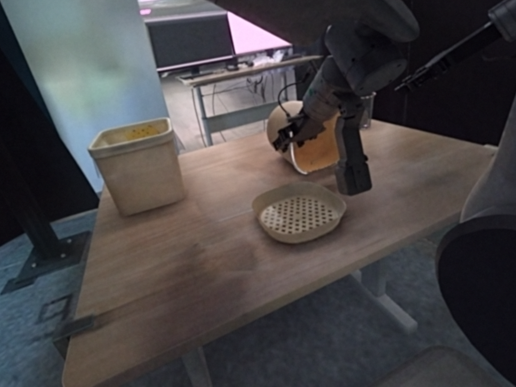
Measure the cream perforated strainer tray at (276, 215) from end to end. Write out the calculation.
Physical size ≈ 13.8 cm
Edge pixels: (261, 226), (339, 196)
Apparent size = √((339 − 261)² + (226 − 196)²) = 84 px
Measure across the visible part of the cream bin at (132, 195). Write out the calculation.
Physical size ≈ 14.0 cm
Edge pixels: (111, 197), (182, 177)
Apparent size = √((182 − 111)² + (197 − 177)²) = 74 px
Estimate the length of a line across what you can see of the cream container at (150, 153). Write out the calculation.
Physical size ≈ 17.5 cm
Edge pixels: (96, 174), (181, 142)
Apparent size = √((181 − 96)² + (174 − 142)²) = 91 px
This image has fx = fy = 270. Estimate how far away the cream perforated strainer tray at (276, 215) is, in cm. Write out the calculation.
Distance = focal length × physical size / apparent size = 270 × 13.8 / 84 = 44.4 cm
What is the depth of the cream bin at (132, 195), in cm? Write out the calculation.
Distance = focal length × physical size / apparent size = 270 × 14.0 / 74 = 51.1 cm
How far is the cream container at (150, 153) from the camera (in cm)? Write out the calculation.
Distance = focal length × physical size / apparent size = 270 × 17.5 / 91 = 51.9 cm
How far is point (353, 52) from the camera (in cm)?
29.3
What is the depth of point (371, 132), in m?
0.76
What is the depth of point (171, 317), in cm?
32.0
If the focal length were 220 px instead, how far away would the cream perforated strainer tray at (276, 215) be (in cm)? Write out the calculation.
Distance = focal length × physical size / apparent size = 220 × 13.8 / 84 = 36.1 cm
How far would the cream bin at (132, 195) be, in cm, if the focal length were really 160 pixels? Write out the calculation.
Distance = focal length × physical size / apparent size = 160 × 14.0 / 74 = 30.3 cm
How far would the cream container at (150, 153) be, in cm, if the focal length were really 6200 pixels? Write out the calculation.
Distance = focal length × physical size / apparent size = 6200 × 17.5 / 91 = 1192.3 cm
